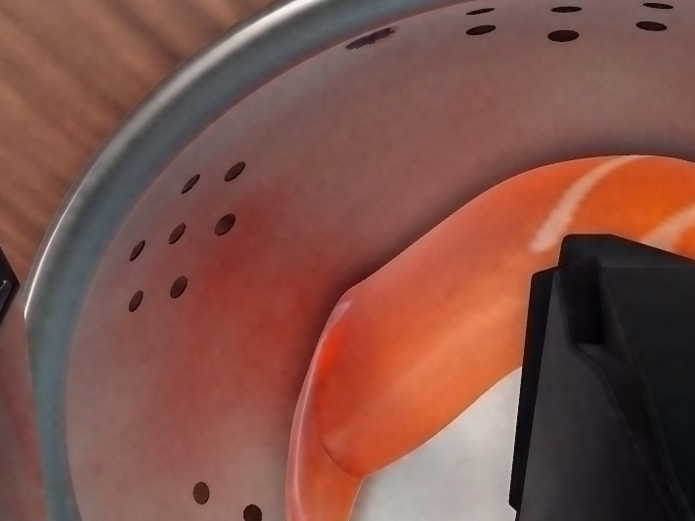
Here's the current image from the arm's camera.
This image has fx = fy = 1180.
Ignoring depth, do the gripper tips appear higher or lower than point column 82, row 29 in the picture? lower
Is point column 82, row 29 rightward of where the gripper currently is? no
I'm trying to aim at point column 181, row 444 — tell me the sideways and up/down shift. 0.9cm left, 3.1cm down
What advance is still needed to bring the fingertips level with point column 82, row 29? 5.5cm
